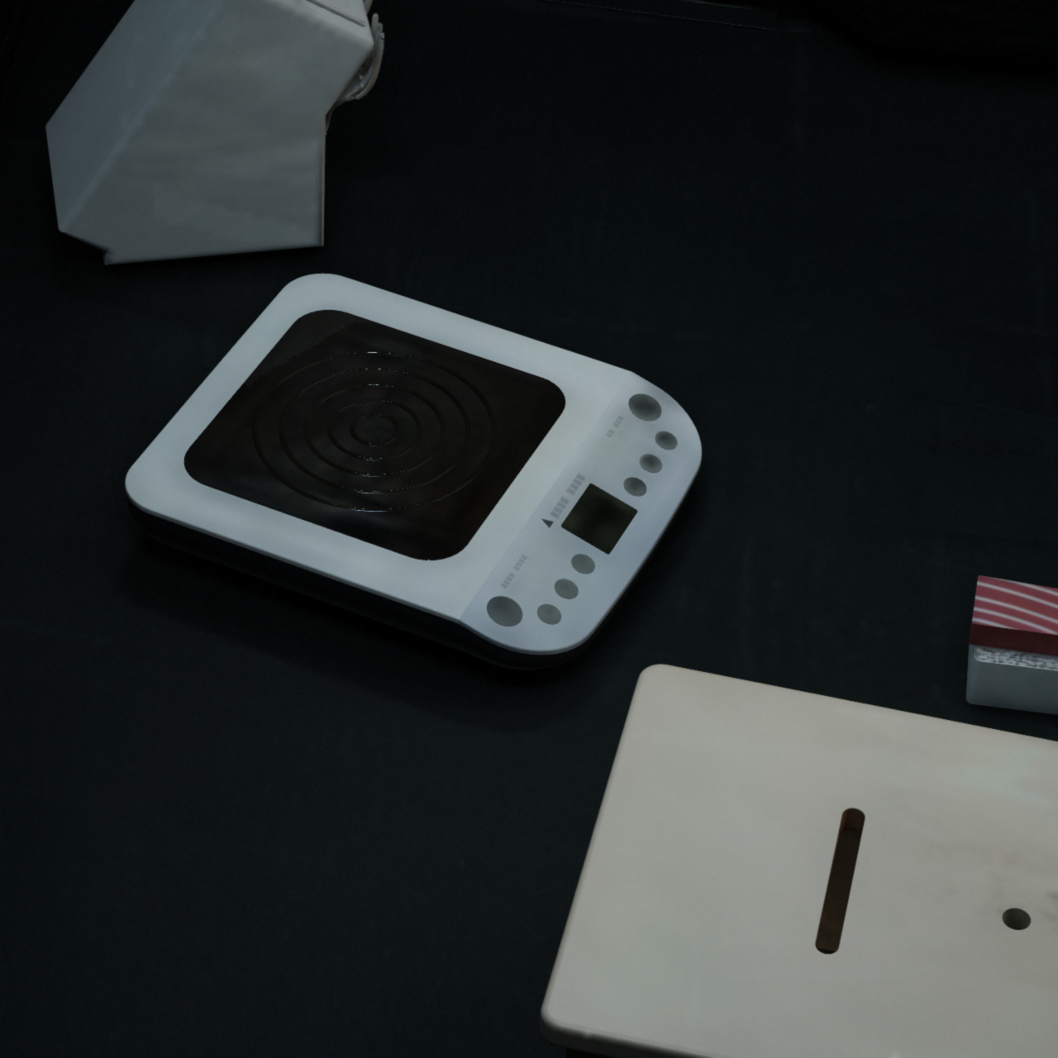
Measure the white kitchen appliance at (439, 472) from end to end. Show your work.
Physical span ≈ 18.4 cm
Edge pixels: (200, 385), (655, 551)
Span in pixels = sqrt((655 - 200)^2 + (551 - 385)^2) = 484 px
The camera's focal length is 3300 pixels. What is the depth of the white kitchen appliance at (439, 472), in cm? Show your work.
Distance = focal length * physical span / span in pixels = 3300 * 18.4 / 484 = 125.5 cm
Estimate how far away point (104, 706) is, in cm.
116.0
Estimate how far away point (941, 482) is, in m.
1.269
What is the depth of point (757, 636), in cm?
120.1
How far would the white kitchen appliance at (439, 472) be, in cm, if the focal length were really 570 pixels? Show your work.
Distance = focal length * physical span / span in pixels = 570 * 18.4 / 484 = 21.7 cm
